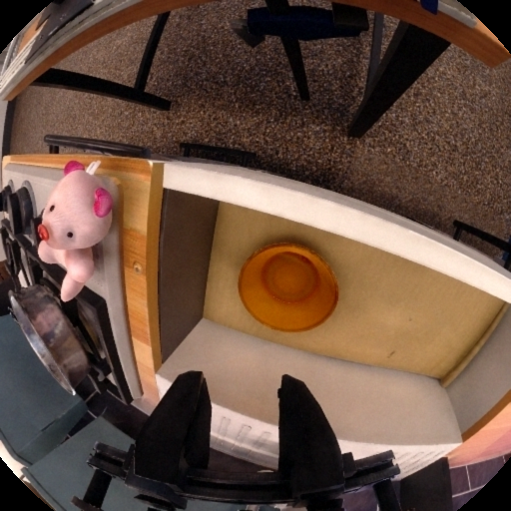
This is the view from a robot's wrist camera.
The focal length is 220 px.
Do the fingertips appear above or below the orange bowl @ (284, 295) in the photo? Below.
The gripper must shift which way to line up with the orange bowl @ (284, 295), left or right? Right.
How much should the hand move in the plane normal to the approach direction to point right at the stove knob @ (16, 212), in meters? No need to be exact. 0.21 m left, 0.08 m up.
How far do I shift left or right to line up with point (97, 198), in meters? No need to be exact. 0.06 m left.
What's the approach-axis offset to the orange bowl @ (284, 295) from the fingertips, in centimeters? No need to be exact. Approx. 12 cm.
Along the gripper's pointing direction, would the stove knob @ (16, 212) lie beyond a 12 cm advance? No.
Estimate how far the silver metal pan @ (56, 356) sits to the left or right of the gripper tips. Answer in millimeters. 124 mm left.
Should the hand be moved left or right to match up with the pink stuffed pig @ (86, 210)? Left.
